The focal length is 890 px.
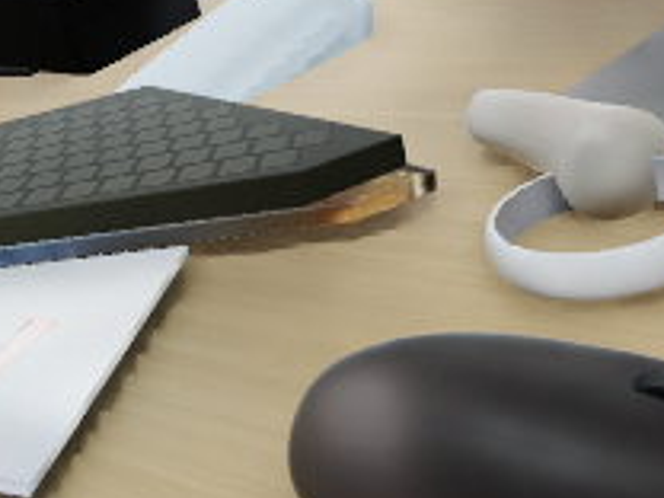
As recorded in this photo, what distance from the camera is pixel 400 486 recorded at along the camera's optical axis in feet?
0.713

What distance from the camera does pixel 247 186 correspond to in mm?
380

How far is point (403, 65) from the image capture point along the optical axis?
0.586 metres

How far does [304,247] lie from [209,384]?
0.315 feet

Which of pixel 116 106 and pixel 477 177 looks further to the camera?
pixel 116 106

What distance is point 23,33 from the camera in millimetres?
734

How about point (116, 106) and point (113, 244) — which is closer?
point (113, 244)

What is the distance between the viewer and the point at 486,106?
16.50 inches

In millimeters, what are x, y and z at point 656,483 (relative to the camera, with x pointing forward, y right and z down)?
(196, 69, 50)

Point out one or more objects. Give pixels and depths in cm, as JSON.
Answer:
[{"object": "computer mouse", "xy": [470, 464], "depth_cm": 20.6}, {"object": "headset controller", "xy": [588, 158], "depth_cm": 35.3}]

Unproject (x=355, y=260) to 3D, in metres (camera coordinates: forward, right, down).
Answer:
(0.375, 0.010, 0.004)

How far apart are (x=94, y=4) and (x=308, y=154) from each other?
40.8cm

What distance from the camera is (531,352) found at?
0.221 meters

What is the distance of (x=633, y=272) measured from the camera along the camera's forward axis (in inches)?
11.87

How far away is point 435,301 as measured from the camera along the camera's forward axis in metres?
0.337

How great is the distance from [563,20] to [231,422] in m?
0.415

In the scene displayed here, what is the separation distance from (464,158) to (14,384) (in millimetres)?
238
